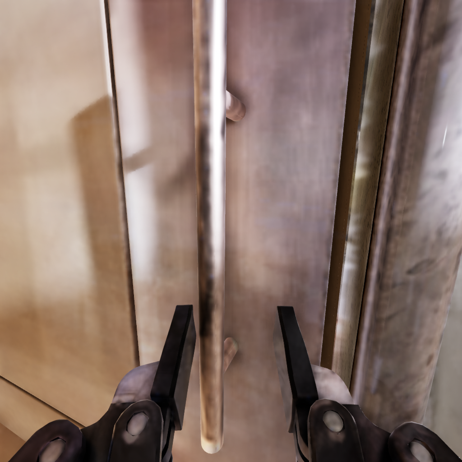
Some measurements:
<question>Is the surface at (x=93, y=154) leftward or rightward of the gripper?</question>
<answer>left</answer>
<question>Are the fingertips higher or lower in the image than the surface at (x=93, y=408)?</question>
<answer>higher</answer>
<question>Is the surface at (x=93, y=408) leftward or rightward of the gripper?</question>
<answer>left</answer>
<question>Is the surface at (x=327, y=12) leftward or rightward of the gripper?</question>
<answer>right</answer>
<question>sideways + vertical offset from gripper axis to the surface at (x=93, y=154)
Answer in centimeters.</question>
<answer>left 9.1 / up 5.8</answer>
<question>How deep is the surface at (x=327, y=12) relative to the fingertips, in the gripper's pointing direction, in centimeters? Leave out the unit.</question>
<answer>4.4</answer>
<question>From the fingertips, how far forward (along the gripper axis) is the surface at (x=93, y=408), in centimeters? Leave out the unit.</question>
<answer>4.0</answer>
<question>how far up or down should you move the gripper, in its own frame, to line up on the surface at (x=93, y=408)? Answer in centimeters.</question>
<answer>down 15.7</answer>
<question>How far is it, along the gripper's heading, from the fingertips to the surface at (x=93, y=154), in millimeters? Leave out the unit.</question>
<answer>85</answer>
